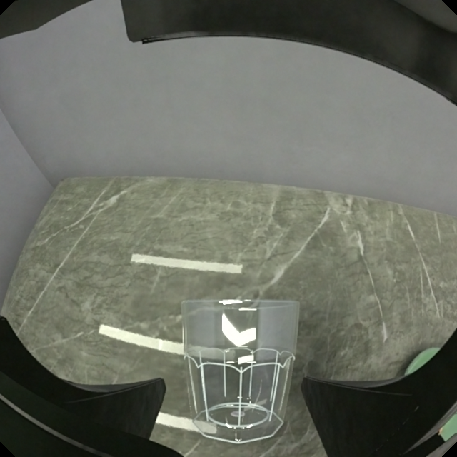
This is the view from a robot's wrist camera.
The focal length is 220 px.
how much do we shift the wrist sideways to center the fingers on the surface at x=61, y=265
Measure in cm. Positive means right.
-20.6
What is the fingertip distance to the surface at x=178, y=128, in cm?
22.7
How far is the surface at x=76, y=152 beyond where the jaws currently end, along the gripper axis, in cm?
17.1
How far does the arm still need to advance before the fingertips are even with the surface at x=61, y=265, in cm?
10.7
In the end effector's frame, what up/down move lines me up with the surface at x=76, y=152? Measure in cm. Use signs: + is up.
16.9
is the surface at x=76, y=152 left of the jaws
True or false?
true
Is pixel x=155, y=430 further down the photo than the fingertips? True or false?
true
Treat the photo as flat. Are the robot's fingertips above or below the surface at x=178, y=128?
below
